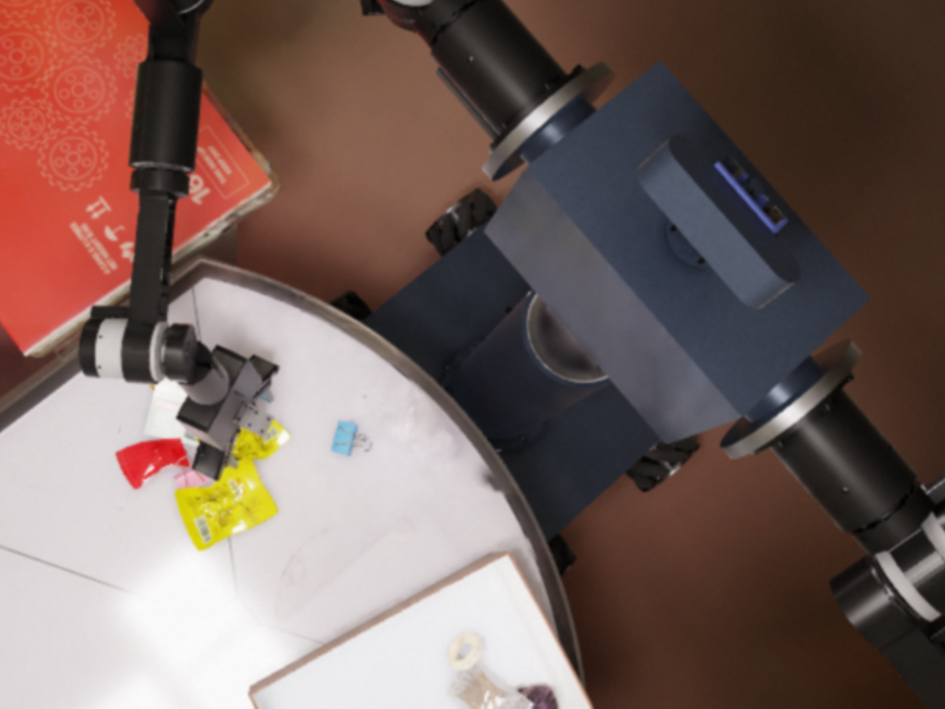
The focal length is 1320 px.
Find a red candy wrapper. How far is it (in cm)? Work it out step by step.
Pixel: (163, 453)
Edge pixels: (123, 471), (182, 445)
Size in the image = √((182 - 123)² + (471 - 445)²) = 64 px
Actual size ≈ 7.8 cm
Depth = focal length × actual size / size in the image = 1320 × 7.8 / 64 = 160.9 cm
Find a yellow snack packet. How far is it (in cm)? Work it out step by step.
Pixel: (239, 492)
Edge pixels: (183, 523), (263, 485)
Size in the image = √((263 - 183)² + (523 - 485)²) = 89 px
Actual size ≈ 10.6 cm
Depth = focal length × actual size / size in the image = 1320 × 10.6 / 89 = 157.2 cm
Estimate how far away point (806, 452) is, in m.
1.275
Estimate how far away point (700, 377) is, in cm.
122.3
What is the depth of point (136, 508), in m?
1.624
